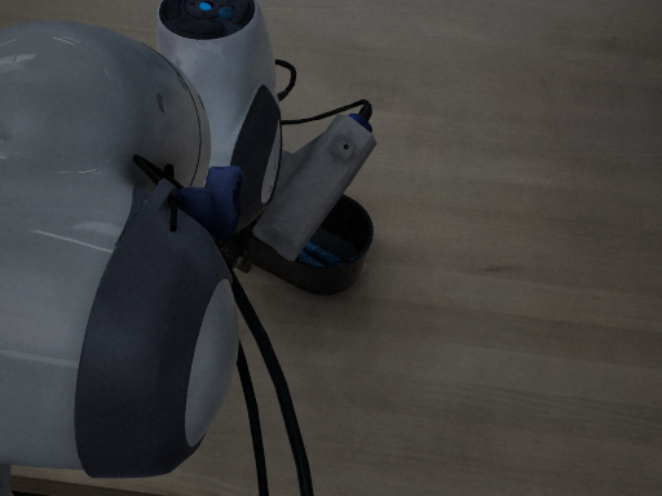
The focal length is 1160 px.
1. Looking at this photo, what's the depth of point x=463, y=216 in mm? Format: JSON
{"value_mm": 1223}
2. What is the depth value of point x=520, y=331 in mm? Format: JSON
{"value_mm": 1140}
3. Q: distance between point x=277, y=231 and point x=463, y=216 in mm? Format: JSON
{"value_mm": 343}
